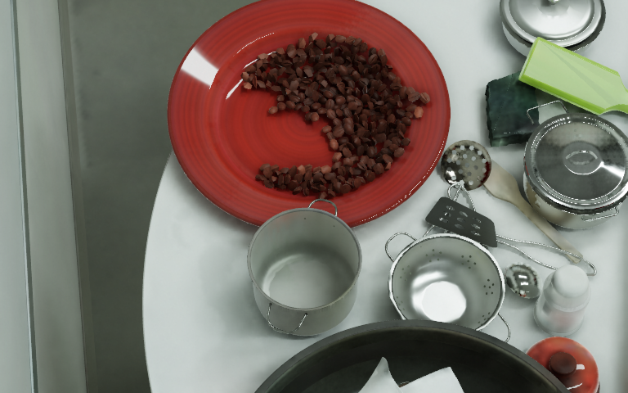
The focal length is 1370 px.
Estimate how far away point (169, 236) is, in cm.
122.4
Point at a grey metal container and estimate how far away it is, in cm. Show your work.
Position in the image: (323, 261)
Edges: (284, 211), (329, 330)
Apparent size = sqrt((329 - 284)^2 + (330 - 211)^2) = 127 px
Real size: about 10.8 cm
Distance = focal length * real size / apparent size = 1370 * 10.8 / 127 = 116.5 cm
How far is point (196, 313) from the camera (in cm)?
118.8
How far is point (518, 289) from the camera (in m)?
1.177
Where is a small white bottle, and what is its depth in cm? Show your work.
Position in the image: (563, 305)
Edges: (540, 293), (586, 308)
Apparent size = sqrt((586 - 540)^2 + (308 - 293)^2) = 48 px
Real size: about 3.9 cm
Distance = focal length * real size / apparent size = 1370 * 3.9 / 48 = 111.3 cm
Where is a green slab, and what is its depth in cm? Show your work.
Position in the image: (548, 68)
Edges: (569, 102), (588, 59)
Apparent size = sqrt((588 - 569)^2 + (102 - 59)^2) = 47 px
Real size: about 4.4 cm
Distance = focal length * real size / apparent size = 1370 * 4.4 / 47 = 128.3 cm
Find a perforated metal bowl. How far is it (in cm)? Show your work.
Position in the image: (457, 270)
Edges: (390, 268), (504, 293)
Apparent size = sqrt((504 - 390)^2 + (293 - 268)^2) = 117 px
Real size: about 9.7 cm
Distance = focal length * real size / apparent size = 1370 * 9.7 / 117 = 113.6 cm
